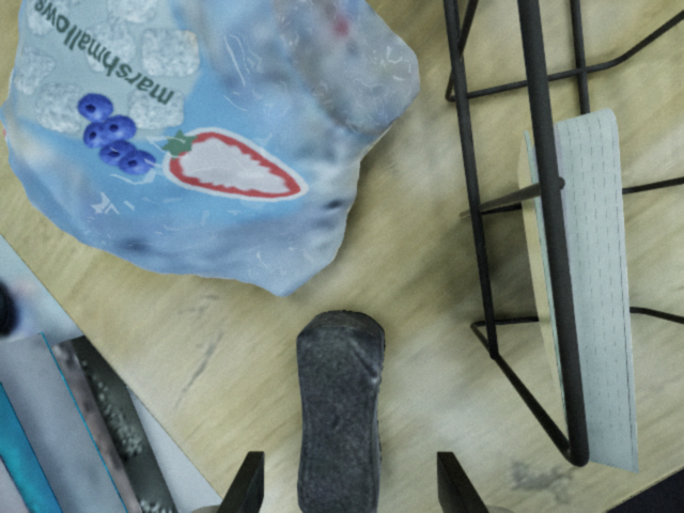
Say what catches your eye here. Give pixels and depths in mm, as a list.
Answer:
- black holder [557,234]: 57 mm
- black block [342,344]: 151 mm

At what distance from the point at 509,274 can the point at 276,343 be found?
16.0cm

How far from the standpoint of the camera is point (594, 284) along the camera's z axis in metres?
0.07

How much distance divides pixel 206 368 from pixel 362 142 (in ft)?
0.64

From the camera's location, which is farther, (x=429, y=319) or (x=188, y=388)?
(x=188, y=388)

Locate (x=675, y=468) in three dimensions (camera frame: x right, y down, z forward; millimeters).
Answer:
(194, 123, 155)

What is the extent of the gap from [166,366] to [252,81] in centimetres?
21.3

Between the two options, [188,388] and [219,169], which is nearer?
[219,169]

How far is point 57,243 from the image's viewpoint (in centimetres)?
21.6

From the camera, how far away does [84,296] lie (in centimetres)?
21.6

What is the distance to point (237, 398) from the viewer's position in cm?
20.0

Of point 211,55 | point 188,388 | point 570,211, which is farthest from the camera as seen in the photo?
point 188,388

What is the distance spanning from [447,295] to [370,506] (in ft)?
0.43

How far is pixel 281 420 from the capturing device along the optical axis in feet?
0.64

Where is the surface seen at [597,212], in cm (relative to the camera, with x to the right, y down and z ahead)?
(6.0, -1.0, 6.3)

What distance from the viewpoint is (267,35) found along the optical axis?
0.10 m

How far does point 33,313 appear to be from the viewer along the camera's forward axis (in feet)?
0.96

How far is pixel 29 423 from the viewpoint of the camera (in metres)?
0.22
